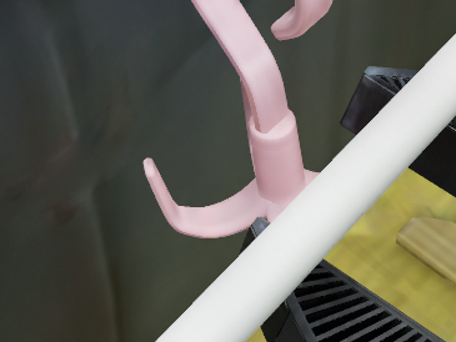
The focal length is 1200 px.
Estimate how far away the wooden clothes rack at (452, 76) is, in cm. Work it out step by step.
Physical span ~ 1.3 cm
Edges: (331, 161), (374, 203)
Span in pixels = sqrt((374 - 331)**2 + (203 - 161)**2) = 60 px
Distance from the camera = focal length * physical span / span in pixels = 1200 * 1.3 / 60 = 26.0 cm
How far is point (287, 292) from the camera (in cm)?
23.5
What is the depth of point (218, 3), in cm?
28.1
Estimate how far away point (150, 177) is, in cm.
30.4
